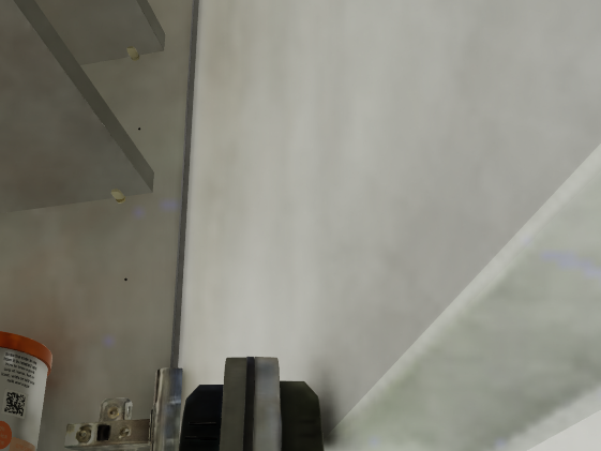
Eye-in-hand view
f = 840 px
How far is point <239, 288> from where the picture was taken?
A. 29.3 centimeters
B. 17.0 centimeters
A
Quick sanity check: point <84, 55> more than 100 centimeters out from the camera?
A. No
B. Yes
A
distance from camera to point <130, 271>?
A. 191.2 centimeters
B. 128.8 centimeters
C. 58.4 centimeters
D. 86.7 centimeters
C
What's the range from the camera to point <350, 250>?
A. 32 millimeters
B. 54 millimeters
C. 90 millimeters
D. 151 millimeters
D
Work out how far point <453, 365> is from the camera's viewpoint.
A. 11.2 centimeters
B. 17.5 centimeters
A
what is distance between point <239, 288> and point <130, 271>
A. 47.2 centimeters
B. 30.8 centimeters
B
